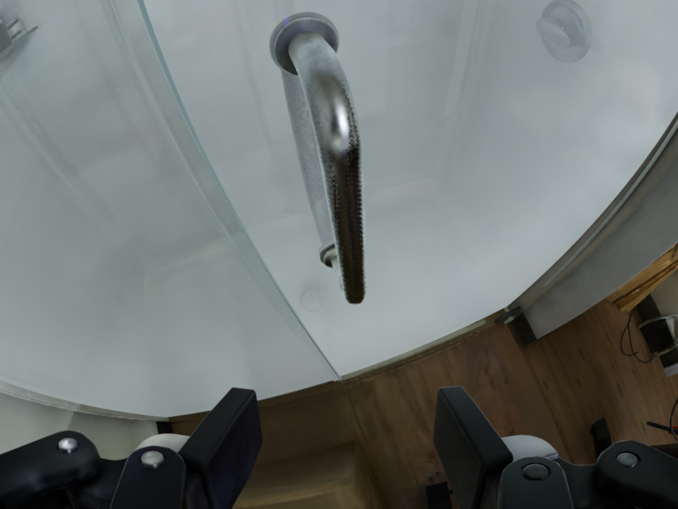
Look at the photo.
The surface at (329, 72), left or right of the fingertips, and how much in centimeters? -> left by 0.7
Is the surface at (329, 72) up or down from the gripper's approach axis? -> up
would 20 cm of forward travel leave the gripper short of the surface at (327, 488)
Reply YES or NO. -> YES.
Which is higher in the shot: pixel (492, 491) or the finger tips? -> The finger tips.
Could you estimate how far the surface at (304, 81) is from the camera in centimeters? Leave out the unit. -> 10.6
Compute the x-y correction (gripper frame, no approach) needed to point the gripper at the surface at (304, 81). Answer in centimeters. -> left by 1.7, up by 11.5
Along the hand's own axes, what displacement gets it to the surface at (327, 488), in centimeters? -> left by 4.2, down by 32.4, forward by 28.4
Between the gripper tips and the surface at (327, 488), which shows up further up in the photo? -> The gripper tips.
